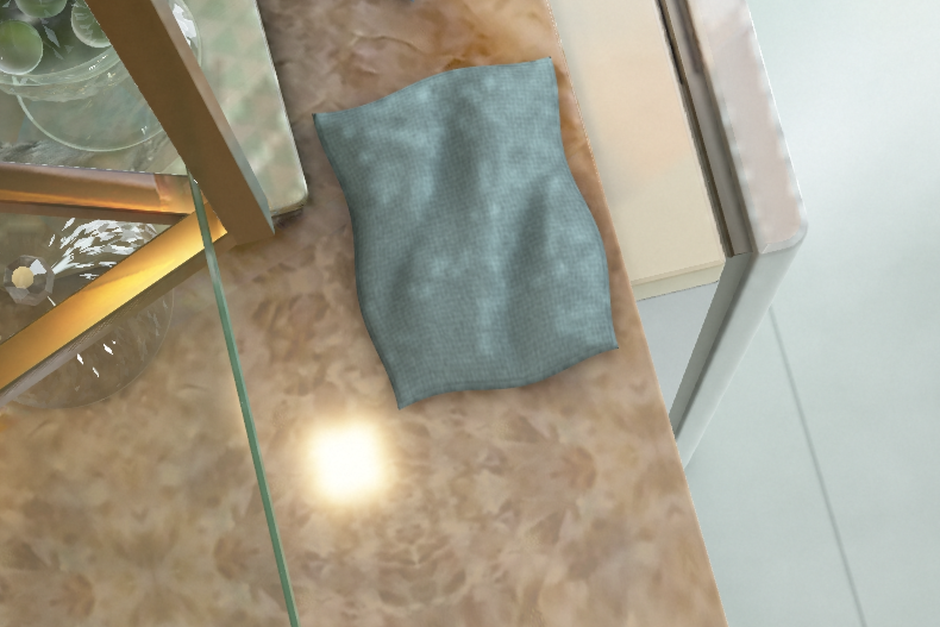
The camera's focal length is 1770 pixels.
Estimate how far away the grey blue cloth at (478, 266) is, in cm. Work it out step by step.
True span ≈ 15.2 cm
Endpoints: (431, 76), (509, 387)
Apparent span = √((509 - 431)² + (387 - 76)²) = 321 px
Depth = focal length · true span / apparent span = 1770 · 15.2 / 321 = 83.8 cm
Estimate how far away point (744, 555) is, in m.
1.644
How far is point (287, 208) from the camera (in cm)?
82.7
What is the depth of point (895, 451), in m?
1.651
